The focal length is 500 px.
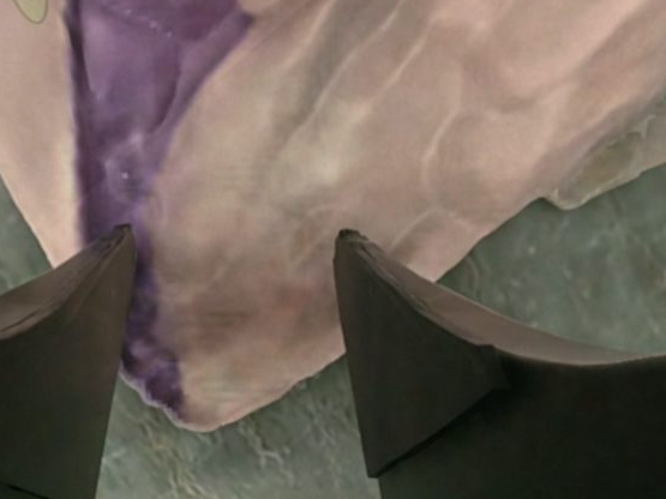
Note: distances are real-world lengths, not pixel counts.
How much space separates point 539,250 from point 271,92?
0.339ft

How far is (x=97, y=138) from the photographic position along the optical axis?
0.136 meters

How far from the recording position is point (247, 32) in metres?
0.146

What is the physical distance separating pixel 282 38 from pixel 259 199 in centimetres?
4.8

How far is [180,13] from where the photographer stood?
0.136m

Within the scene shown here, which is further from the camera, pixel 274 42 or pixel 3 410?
pixel 274 42

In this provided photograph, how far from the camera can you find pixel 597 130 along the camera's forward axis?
0.575ft

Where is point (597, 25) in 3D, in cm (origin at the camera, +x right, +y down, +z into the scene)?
(7.4, -6.7, 16.8)

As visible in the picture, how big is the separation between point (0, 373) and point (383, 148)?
12.6 centimetres

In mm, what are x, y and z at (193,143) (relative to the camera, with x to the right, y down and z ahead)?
(-44, -33, 146)

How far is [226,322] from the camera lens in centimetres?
15.5

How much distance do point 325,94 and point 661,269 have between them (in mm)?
128

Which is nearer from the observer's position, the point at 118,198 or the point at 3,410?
the point at 3,410

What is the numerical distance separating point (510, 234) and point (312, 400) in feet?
0.284

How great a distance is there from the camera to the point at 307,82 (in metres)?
0.152

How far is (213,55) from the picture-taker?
0.472 ft

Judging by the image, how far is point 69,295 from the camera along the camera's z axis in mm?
85

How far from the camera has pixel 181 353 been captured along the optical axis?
15.2 centimetres

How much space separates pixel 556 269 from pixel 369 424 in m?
0.098

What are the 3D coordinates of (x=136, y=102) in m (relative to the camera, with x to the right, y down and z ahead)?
(-0.059, -0.044, 0.138)
